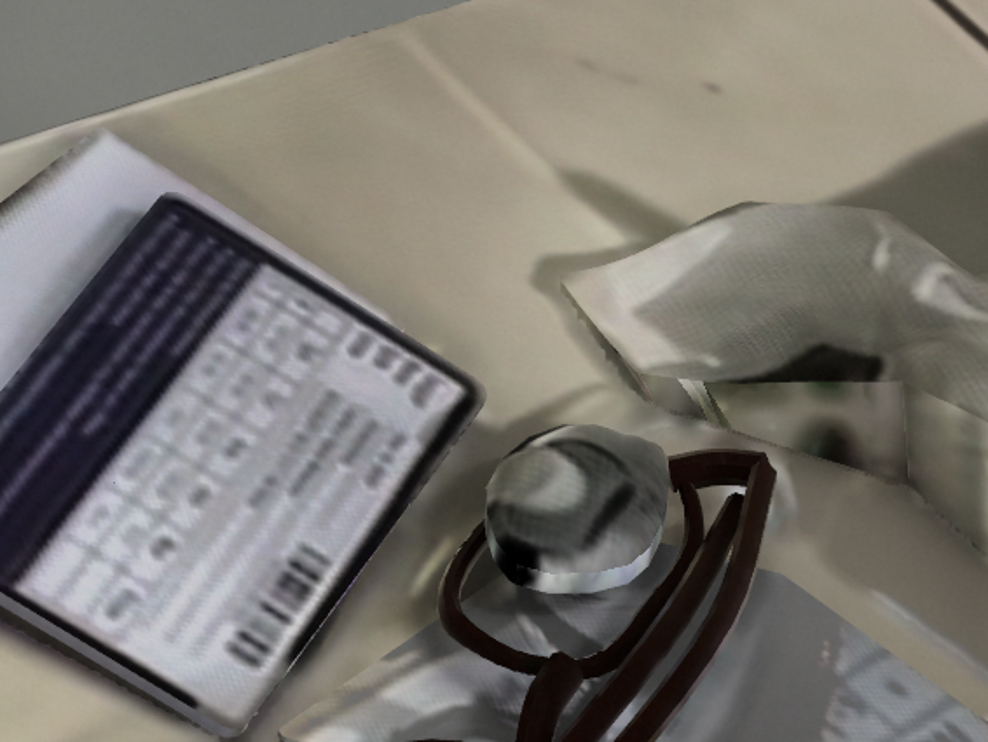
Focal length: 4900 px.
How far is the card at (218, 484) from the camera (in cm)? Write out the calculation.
Actual size ≈ 5.4 cm
Opposite edges: (34, 348), (352, 582)
Size in pixels = √((352 - 34)² + (582 - 348)²) = 395 px
Distance = focal length × actual size / size in pixels = 4900 × 5.4 / 395 = 67.0 cm
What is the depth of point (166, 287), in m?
0.680
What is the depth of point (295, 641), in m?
0.642
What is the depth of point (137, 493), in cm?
65.0
